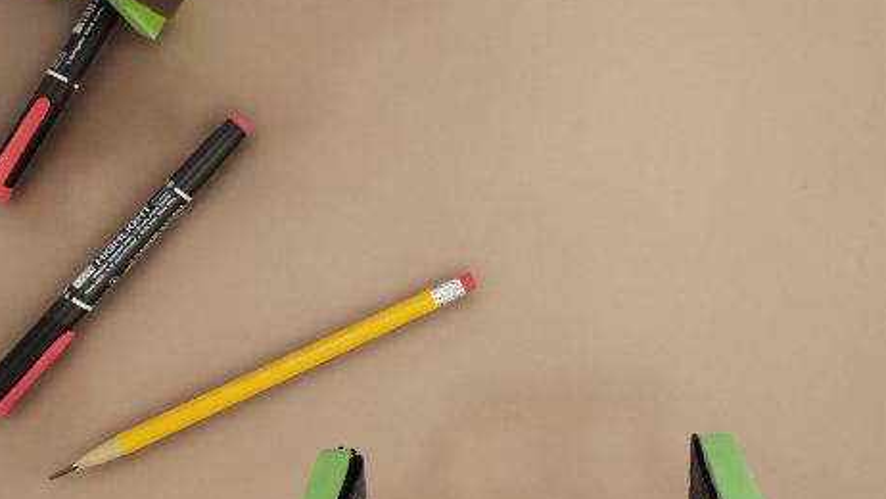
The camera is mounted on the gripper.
- Depth to the marker seen at (85, 52), please. I need it in centimeters.
- 27.4 centimetres.
- Tell me the sideways distance I'd have to cover to line up with the marker seen at (85, 52). I need it in centimeters.
- Left 15.9 centimetres.
- Are the gripper and point (537, 248) aligned to within 2 centimetres?
- Yep.
- So how far away from us is the black pen seen at (62, 308) in this picture, in centimeters?
- 26.1 centimetres.
